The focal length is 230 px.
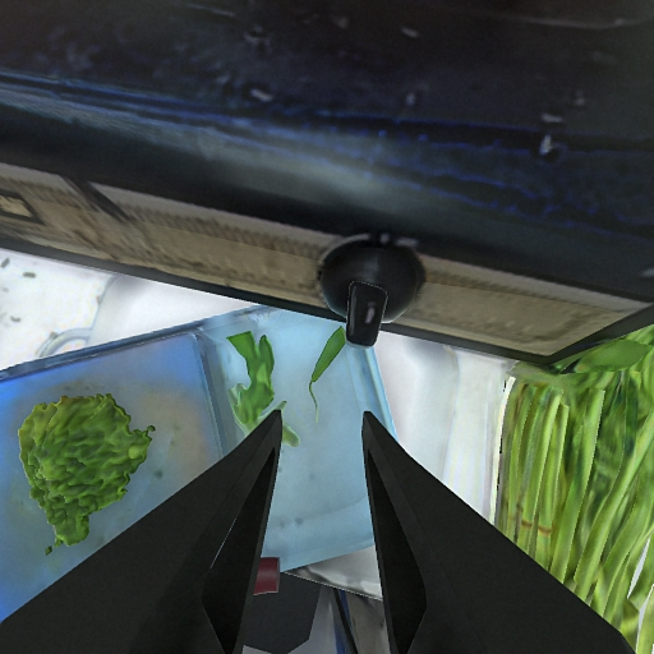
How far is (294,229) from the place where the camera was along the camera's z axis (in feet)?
0.34

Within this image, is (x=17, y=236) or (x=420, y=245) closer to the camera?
(x=420, y=245)

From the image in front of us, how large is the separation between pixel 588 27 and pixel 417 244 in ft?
0.34

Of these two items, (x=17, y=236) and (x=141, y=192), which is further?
(x=17, y=236)

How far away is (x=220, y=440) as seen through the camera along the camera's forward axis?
0.16 m

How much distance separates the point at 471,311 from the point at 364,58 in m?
0.12

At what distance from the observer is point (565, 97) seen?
0.282ft

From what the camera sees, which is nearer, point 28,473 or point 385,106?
point 385,106

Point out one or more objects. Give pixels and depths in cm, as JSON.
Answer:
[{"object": "loose green leaf", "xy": [327, 351], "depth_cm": 18.3}, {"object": "green leaf sprig", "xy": [258, 377], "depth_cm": 18.3}]

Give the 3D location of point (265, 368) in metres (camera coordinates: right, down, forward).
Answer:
(-0.050, 0.034, 0.184)

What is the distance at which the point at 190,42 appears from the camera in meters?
0.09

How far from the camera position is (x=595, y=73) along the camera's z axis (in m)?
0.09

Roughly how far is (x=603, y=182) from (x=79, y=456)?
301 millimetres

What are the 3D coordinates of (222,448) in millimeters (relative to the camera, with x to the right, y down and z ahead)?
(-74, 86, 161)

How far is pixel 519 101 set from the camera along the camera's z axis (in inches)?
3.38

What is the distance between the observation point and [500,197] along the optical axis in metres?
0.09

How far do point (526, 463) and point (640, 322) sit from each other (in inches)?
4.73

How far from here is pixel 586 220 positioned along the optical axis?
8.8 centimetres
